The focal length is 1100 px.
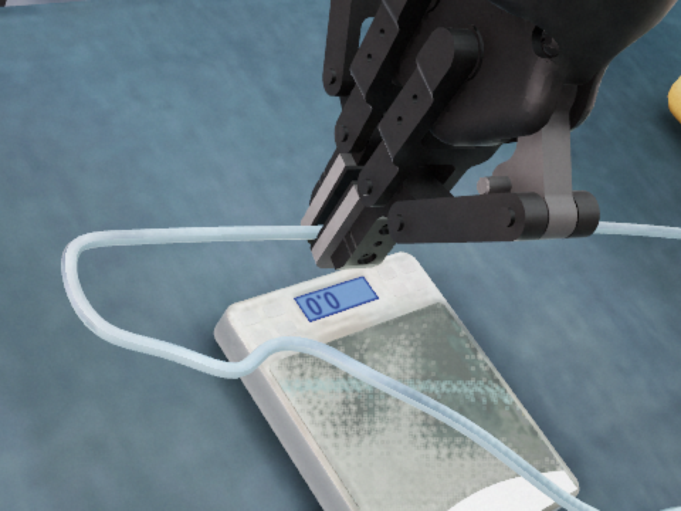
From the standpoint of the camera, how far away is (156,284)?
43.2cm

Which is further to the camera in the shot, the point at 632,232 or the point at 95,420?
the point at 632,232

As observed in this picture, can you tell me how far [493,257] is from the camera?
53.5cm

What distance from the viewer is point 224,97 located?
517mm

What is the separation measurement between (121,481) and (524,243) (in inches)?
10.15

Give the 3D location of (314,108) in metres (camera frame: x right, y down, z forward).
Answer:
(-0.013, -0.072, 0.542)

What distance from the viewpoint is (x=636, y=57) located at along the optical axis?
0.72 metres

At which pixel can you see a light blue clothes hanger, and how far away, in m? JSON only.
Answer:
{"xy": [572, 506], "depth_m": 0.324}

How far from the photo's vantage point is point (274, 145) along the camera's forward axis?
0.51m

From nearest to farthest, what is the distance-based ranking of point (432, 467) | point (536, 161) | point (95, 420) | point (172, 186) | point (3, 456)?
1. point (536, 161)
2. point (3, 456)
3. point (95, 420)
4. point (432, 467)
5. point (172, 186)

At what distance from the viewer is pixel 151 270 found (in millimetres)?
435

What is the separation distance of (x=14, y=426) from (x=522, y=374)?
23.0 centimetres

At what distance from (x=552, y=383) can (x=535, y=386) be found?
1.1 cm

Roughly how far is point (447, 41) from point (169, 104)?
247 millimetres

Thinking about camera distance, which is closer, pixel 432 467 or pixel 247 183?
pixel 432 467

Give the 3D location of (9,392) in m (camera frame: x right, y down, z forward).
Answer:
(-0.114, 0.047, 0.376)

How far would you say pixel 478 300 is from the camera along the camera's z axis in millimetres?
512

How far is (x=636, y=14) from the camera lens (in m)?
0.25
